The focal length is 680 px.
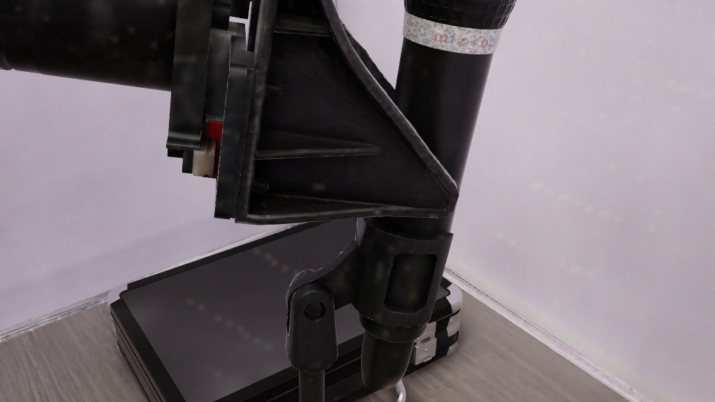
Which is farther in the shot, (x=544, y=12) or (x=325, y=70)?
(x=544, y=12)

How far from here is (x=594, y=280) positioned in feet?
2.22

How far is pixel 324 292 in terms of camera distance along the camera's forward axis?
285 mm

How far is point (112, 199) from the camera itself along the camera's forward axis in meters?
0.81

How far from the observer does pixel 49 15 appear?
20.7 cm

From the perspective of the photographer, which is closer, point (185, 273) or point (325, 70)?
point (325, 70)

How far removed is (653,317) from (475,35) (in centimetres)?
49.2

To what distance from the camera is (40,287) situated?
800mm

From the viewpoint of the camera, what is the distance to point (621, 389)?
0.69 metres

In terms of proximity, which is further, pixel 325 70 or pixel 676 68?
pixel 676 68

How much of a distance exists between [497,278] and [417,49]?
0.58 m

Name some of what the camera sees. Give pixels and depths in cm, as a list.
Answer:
- tall black microphone stand [339, 289]: 29.3 cm

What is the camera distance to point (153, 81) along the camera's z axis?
0.23 meters

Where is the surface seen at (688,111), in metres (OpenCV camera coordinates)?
(0.267, -0.072, 0.545)

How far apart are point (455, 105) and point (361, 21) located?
0.62 m

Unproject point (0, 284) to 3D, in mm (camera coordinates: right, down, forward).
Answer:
(-406, 95, 768)

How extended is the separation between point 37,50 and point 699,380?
2.013ft

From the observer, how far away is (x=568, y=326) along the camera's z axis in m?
0.72
